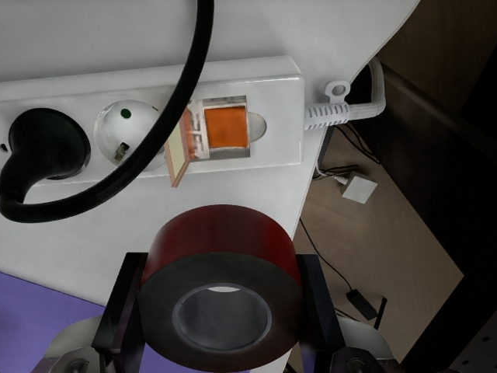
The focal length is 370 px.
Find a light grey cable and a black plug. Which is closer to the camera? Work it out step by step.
Light grey cable: pixel (366, 109), depth: about 21.1 cm
Black plug: pixel (48, 134), depth: about 17.5 cm
Comparison: 17.5 < 21.1
Answer: black plug
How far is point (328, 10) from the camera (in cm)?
19.6
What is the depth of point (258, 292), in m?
0.106
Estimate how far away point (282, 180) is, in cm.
25.0
